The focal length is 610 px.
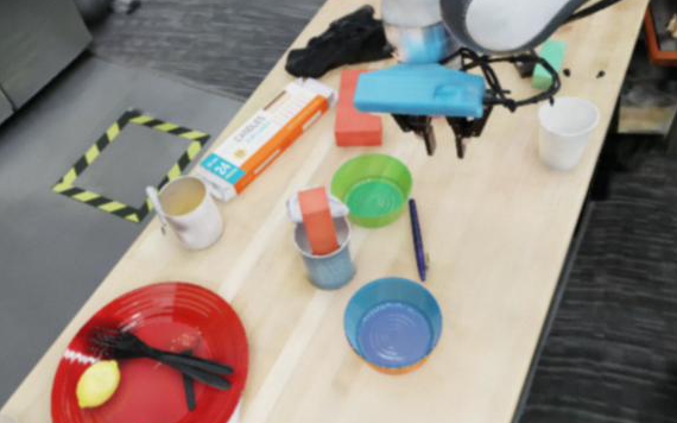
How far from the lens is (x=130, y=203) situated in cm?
238.2

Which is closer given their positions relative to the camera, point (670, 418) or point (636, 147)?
point (670, 418)

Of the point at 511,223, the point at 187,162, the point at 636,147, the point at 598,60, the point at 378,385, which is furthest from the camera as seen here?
the point at 187,162

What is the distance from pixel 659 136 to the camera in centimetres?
213.4

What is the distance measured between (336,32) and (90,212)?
1623mm

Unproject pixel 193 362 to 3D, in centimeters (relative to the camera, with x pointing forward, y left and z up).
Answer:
(78.3, 18.5, -19.2)

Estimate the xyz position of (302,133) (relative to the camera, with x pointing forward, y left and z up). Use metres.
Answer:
(1.042, 0.062, 0.133)

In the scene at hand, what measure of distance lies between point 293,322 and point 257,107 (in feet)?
1.443

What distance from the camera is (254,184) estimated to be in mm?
988

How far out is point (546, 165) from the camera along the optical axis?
0.928 m

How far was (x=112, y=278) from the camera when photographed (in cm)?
91.3

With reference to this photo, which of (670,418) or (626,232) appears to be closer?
(670,418)

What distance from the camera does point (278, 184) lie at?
38.65 inches

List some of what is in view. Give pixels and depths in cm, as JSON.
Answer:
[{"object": "green bowl", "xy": [365, 180], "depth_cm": 95.9}, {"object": "black glove", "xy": [333, 49], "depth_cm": 110.9}, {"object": "black utensil", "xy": [210, 380], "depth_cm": 77.6}, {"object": "white container", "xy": [172, 202], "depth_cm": 92.1}, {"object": "white cup", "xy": [556, 137], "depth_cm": 86.2}, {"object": "blue bowl", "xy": [402, 330], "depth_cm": 79.1}]

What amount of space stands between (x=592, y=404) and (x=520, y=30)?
4.695 ft

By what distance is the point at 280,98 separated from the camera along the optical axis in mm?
1066

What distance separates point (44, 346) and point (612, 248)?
1.862m

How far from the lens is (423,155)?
97.9cm
